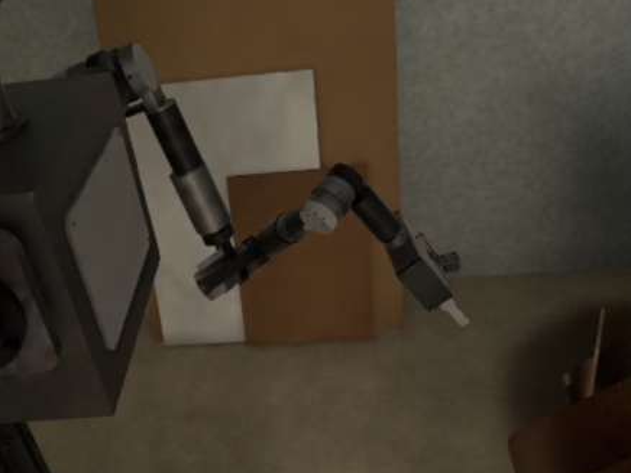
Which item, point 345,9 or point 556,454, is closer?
point 556,454

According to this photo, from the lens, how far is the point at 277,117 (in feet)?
6.816

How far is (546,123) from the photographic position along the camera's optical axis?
2.219 m

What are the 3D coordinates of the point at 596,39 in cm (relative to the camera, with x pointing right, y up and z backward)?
(84.7, 59.4, -206.6)

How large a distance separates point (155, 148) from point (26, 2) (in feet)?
1.919

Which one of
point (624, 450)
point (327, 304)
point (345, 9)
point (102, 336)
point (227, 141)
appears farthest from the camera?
point (327, 304)

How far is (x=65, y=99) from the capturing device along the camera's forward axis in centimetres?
74.0

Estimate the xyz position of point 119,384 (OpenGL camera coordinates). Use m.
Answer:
(-0.219, -0.165, -0.737)

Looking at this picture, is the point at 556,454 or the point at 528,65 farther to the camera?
the point at 528,65

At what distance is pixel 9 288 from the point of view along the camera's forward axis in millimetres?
563

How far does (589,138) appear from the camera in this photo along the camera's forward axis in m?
2.247

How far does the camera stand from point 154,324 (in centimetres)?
238.2

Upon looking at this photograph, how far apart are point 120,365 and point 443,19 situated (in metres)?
1.628

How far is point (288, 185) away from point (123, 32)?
0.692 metres

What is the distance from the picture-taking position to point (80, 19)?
6.649 feet

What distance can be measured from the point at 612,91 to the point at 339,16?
90.3cm

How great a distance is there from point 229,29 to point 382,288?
987 millimetres

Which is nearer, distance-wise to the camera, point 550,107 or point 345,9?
point 345,9

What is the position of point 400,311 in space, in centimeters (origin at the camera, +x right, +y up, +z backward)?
(29.1, -26.0, -233.5)

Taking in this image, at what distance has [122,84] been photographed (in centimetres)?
100.4

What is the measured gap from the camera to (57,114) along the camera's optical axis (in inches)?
27.64

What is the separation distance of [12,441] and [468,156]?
1710 mm

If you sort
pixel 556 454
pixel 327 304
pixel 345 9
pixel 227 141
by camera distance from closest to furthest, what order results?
pixel 556 454
pixel 345 9
pixel 227 141
pixel 327 304
